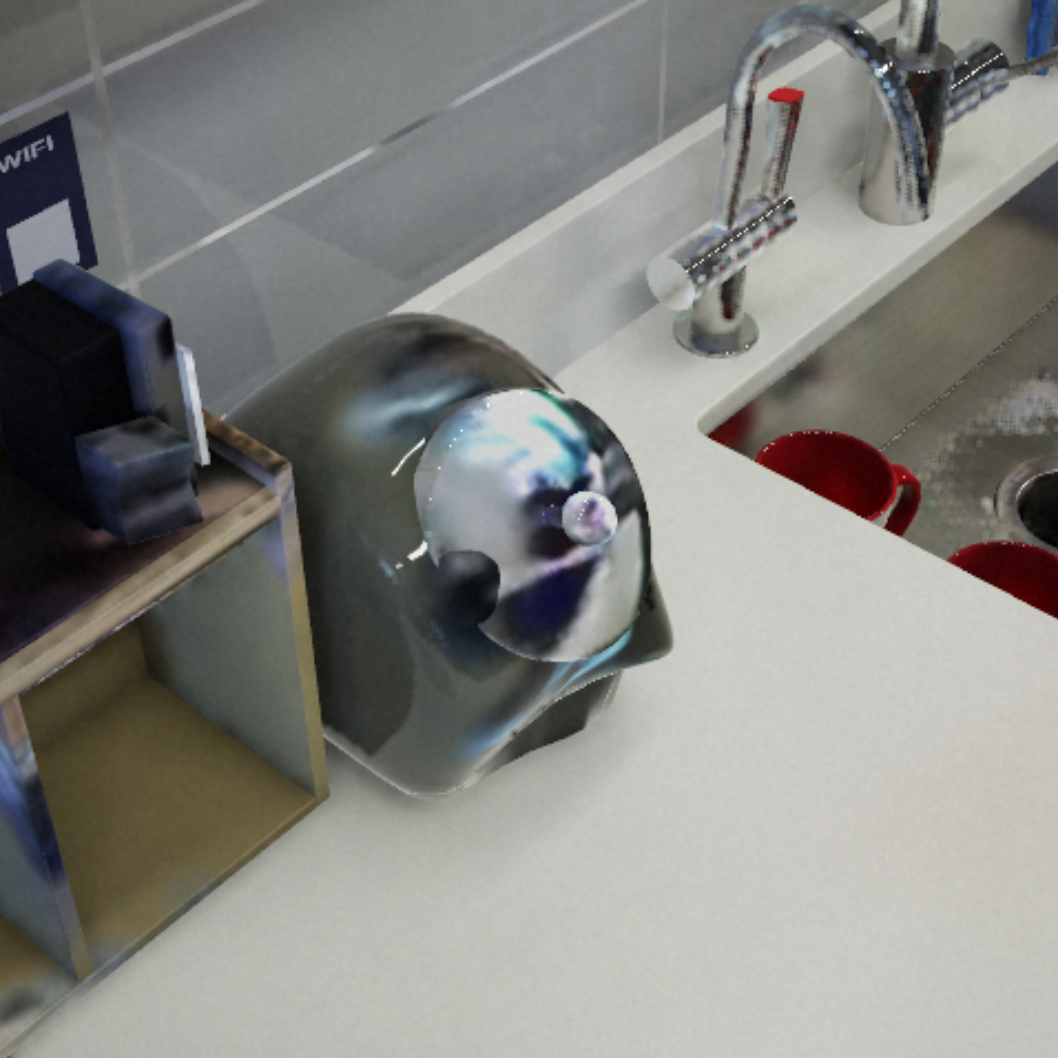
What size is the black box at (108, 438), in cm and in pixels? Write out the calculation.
Actual span ≈ 11.2 cm
Endpoints: (63, 259), (135, 544)
Apparent span = √((135 - 63)² + (544 - 259)²) = 294 px
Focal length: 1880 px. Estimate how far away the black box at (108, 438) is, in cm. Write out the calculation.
Distance from the camera = focal length · actual span / apparent span = 1880 · 11.2 / 294 = 71.6 cm
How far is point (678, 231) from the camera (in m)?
1.160
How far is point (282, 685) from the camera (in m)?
0.835
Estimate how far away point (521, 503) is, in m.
0.787
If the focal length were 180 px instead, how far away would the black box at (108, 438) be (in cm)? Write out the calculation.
Distance from the camera = focal length · actual span / apparent span = 180 · 11.2 / 294 = 6.9 cm
